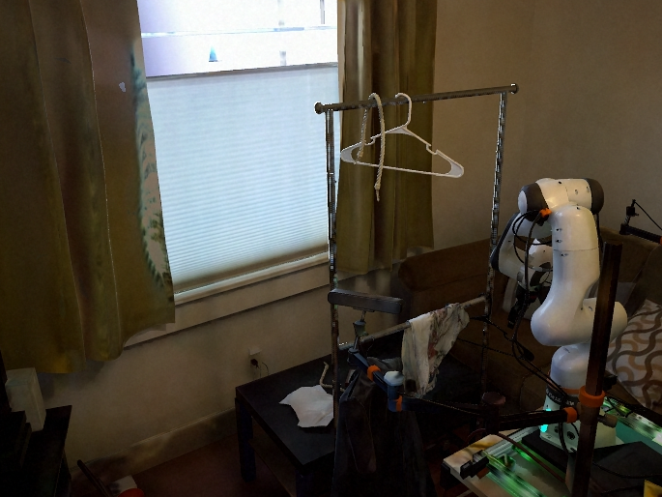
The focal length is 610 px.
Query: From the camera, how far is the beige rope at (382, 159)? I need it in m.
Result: 1.81
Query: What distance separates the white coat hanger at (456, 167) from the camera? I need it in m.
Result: 1.82
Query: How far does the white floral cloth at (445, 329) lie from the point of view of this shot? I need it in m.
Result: 2.21
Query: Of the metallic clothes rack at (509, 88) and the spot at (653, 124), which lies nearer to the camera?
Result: metallic clothes rack at (509, 88)
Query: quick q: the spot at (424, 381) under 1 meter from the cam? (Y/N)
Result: N.
